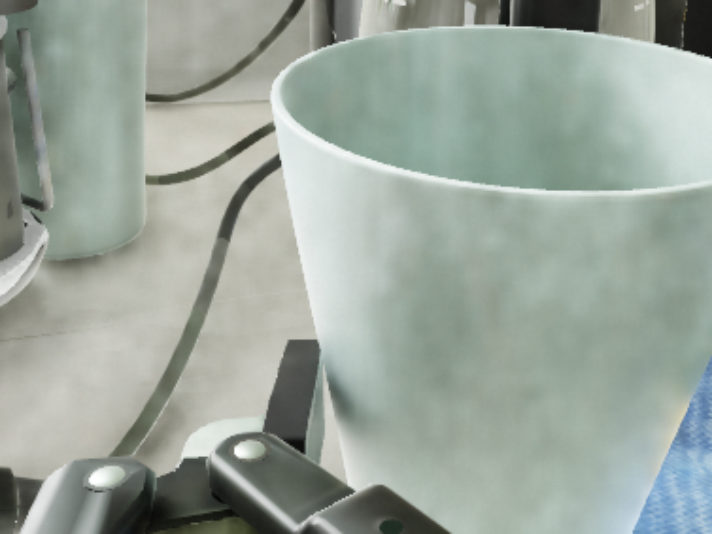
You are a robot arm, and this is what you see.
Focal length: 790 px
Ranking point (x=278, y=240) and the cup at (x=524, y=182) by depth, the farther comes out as point (x=278, y=240).
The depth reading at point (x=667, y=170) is 0.162 meters.
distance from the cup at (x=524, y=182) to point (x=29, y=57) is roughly 0.156 meters
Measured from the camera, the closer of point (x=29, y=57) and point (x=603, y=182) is point (x=603, y=182).
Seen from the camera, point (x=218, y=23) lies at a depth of 0.506 meters.
